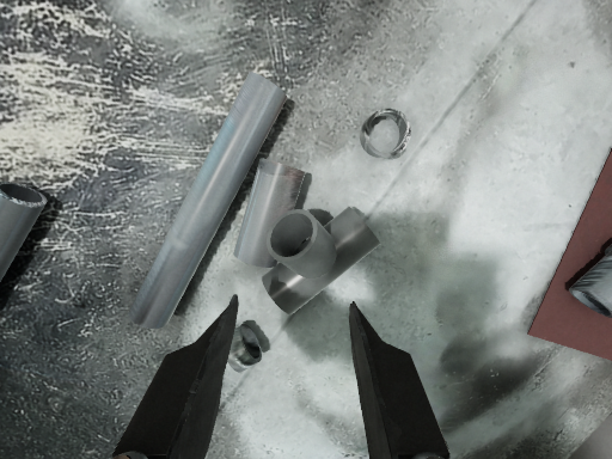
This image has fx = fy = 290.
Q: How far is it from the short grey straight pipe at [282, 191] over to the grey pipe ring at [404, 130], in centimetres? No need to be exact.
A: 7 cm
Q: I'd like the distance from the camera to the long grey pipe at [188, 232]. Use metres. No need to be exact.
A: 0.15 m
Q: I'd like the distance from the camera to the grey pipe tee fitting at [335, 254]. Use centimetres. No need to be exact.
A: 15 cm
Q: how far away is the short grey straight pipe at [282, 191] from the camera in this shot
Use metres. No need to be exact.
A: 0.15 m
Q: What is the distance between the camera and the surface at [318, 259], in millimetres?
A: 138 mm
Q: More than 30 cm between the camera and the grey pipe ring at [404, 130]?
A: No
